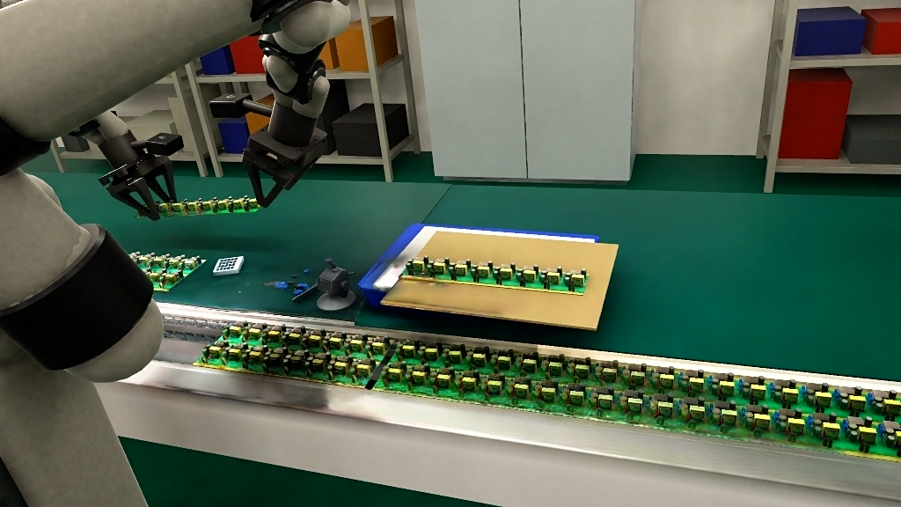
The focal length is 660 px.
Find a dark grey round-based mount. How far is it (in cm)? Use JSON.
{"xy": [336, 290], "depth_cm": 90.8}
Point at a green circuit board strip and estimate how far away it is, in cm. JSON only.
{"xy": [183, 209], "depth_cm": 109.0}
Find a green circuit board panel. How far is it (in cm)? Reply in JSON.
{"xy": [353, 361], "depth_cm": 82.2}
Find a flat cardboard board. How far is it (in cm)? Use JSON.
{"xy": [531, 307], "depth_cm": 78.8}
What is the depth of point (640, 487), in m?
0.65
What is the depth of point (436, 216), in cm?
116.3
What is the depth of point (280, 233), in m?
1.16
